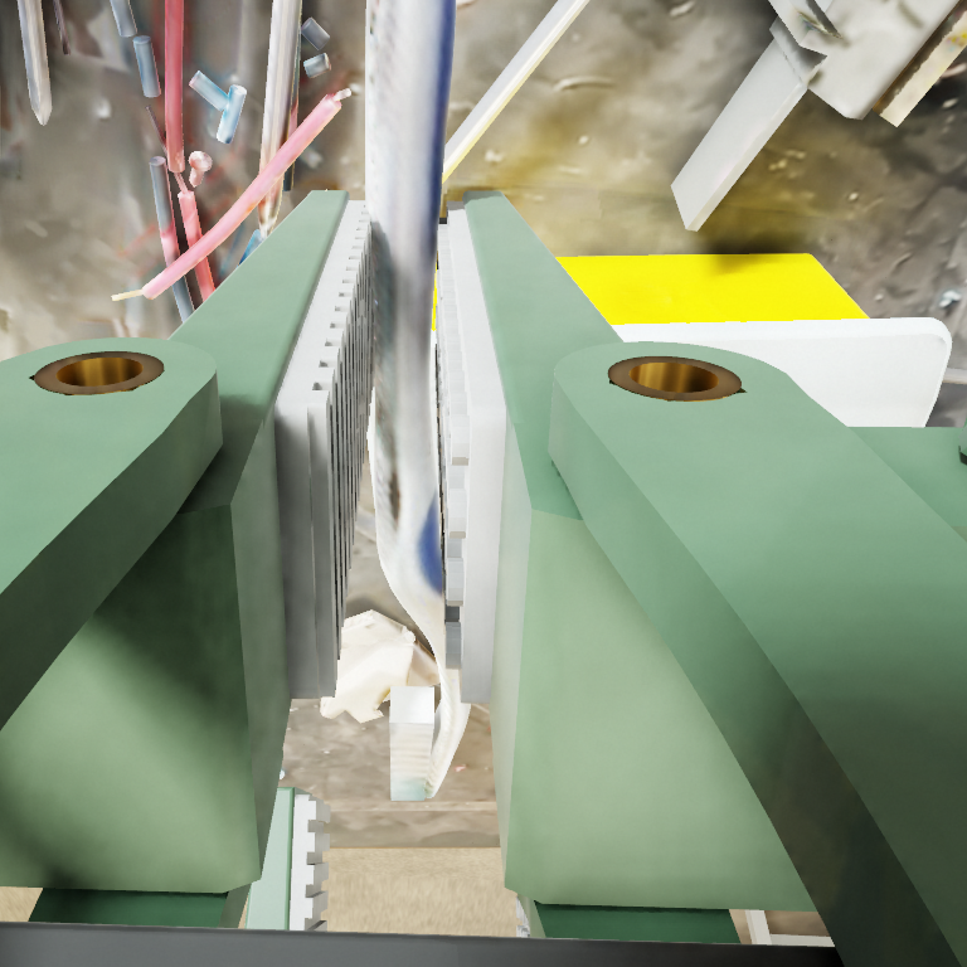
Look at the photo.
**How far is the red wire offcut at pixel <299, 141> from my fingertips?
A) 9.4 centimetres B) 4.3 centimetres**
A

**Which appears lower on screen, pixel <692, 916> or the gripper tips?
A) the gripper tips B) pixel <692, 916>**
B

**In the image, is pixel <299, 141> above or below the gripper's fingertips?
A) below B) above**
B

